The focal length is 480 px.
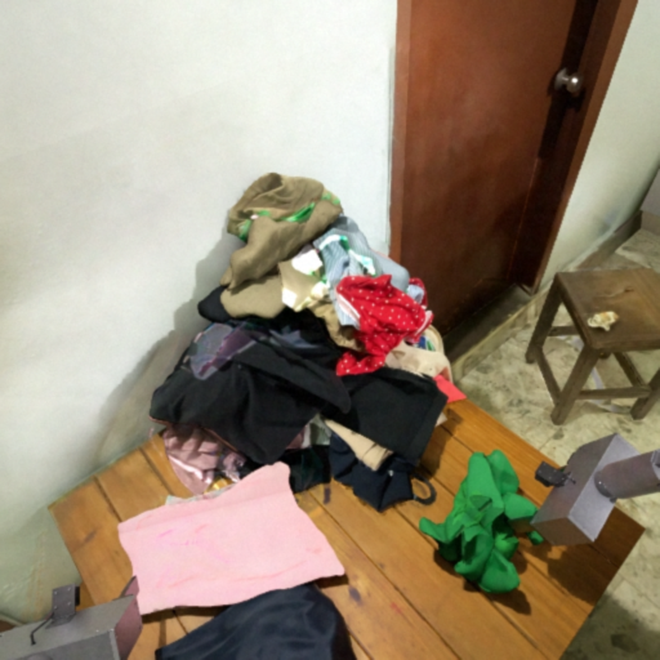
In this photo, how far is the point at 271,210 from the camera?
84.3cm

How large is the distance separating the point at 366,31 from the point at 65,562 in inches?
49.09

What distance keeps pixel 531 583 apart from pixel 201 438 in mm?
639

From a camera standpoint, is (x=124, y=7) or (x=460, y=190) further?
(x=460, y=190)

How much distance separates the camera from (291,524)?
84.6 cm

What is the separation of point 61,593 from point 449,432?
715 millimetres

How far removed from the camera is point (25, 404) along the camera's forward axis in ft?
2.60

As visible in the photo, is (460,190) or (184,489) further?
(460,190)

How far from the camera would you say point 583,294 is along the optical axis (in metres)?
1.68

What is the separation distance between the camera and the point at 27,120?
581 millimetres

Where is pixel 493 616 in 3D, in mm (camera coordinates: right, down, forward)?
(261, 459, 770)

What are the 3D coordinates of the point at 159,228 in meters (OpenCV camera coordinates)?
(-0.277, -0.164, 0.781)

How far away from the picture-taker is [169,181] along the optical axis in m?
0.75

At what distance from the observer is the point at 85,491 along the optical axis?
952mm

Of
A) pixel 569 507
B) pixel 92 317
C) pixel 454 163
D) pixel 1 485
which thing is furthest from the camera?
pixel 454 163

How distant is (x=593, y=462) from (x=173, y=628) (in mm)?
703

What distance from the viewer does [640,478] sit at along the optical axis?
0.58 m
